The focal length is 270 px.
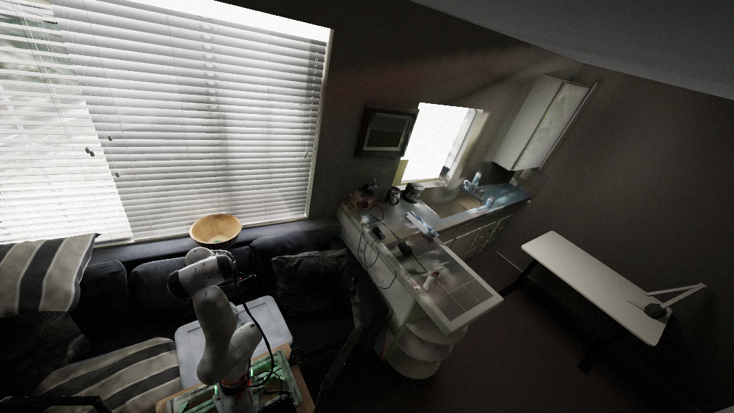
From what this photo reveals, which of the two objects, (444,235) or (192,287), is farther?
(444,235)

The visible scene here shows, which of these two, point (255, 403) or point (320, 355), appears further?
point (320, 355)

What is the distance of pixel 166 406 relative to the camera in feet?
3.754

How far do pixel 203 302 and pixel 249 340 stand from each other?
0.267 metres

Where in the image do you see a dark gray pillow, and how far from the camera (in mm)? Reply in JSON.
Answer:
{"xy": [303, 272], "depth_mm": 1913}

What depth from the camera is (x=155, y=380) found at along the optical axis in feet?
4.428

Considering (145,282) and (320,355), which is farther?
(320,355)

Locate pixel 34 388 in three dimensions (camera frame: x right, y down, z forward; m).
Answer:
(-1.538, 0.845, 1.245)

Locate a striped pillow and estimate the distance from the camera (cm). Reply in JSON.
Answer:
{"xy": [34, 277], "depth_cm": 121.2}

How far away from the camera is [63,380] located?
49.91 inches

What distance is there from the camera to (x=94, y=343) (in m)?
1.539

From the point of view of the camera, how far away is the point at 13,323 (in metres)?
1.212

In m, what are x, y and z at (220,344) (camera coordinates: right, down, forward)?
(-0.529, 0.498, 0.971)

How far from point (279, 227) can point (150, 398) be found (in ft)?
3.941

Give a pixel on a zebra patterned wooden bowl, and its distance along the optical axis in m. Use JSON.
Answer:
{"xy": [210, 229], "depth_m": 1.897}

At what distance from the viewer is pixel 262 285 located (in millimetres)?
2032

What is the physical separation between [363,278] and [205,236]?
1175mm

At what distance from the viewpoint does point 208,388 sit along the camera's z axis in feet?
4.024

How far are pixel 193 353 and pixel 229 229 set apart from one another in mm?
783

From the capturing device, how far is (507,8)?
0.985 meters
